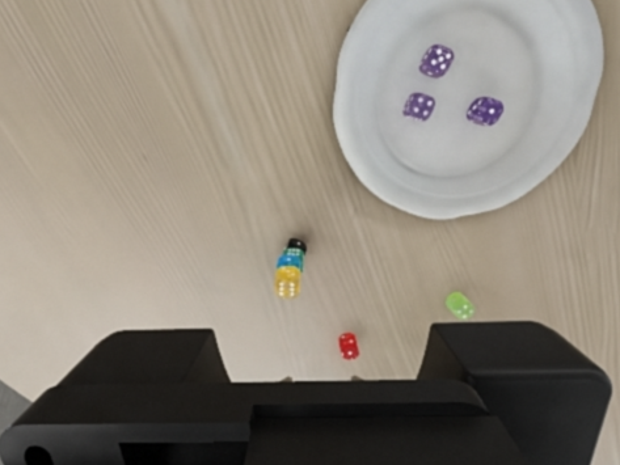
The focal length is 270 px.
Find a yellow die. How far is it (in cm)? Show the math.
Pixel: (283, 278)
Opposite edges: (287, 265), (287, 298)
Size in the image = 298 - 265 = 33 px
True size ≈ 1.8 cm
Distance from the camera = focal length * true size / size in the image = 270 * 1.8 / 33 = 14.7 cm
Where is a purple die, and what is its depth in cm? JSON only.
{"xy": [420, 111], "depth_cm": 16.1}
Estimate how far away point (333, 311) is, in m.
0.217
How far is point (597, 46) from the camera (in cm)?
15.1
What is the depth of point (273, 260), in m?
0.206
